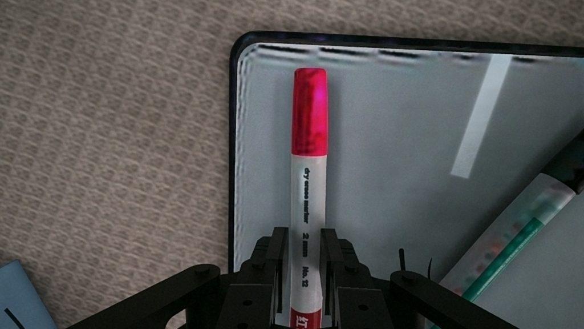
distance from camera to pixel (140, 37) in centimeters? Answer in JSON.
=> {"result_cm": 16.9}
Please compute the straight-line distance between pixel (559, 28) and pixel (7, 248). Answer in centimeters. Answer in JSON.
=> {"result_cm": 32.7}
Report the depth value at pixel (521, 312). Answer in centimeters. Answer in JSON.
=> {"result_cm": 17.7}
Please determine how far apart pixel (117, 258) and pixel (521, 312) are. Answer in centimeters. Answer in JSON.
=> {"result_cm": 23.3}
